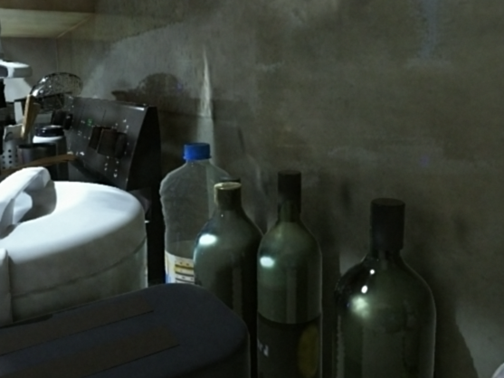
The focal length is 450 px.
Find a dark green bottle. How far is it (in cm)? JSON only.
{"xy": [298, 321], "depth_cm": 47.8}
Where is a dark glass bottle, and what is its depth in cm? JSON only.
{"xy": [367, 300], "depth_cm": 36.0}
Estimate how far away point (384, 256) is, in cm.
37.3
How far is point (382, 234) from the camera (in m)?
0.369
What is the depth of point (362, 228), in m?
0.464
